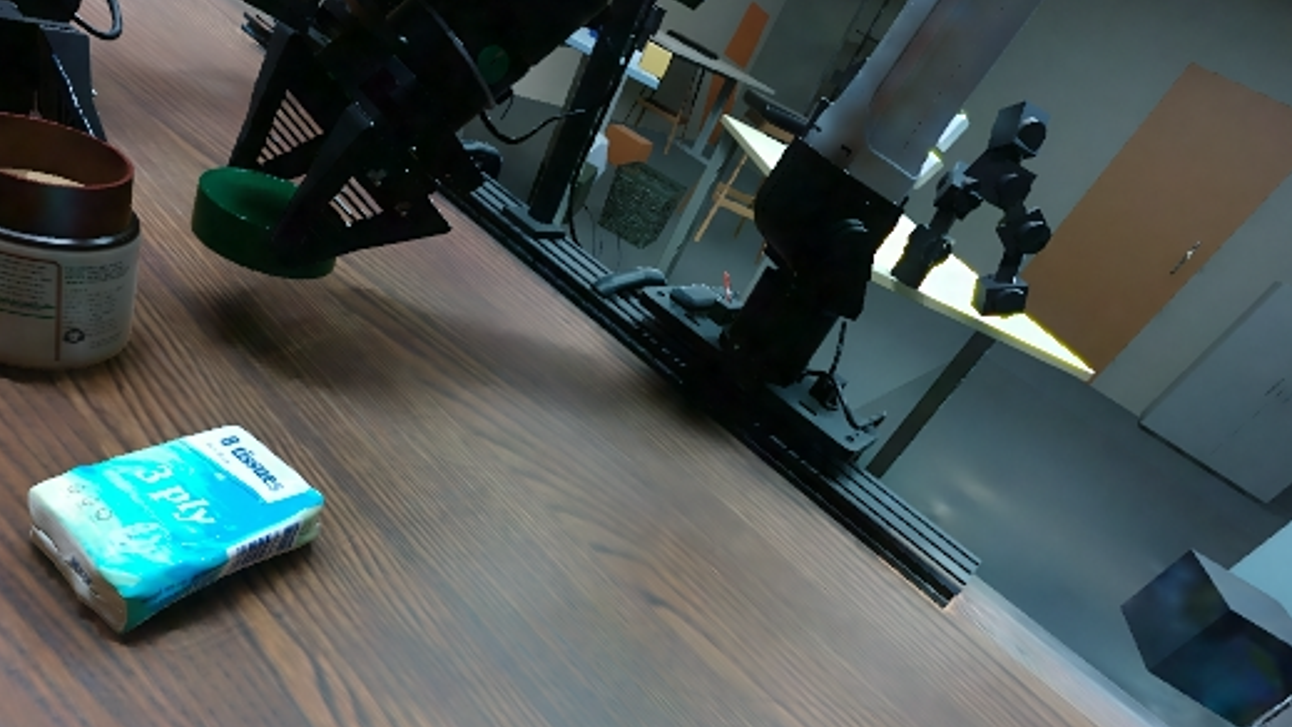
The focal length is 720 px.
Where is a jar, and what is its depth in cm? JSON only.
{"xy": [23, 187], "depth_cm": 25.5}
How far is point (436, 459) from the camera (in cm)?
36.6
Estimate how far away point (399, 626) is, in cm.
27.8
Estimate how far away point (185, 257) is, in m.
0.409
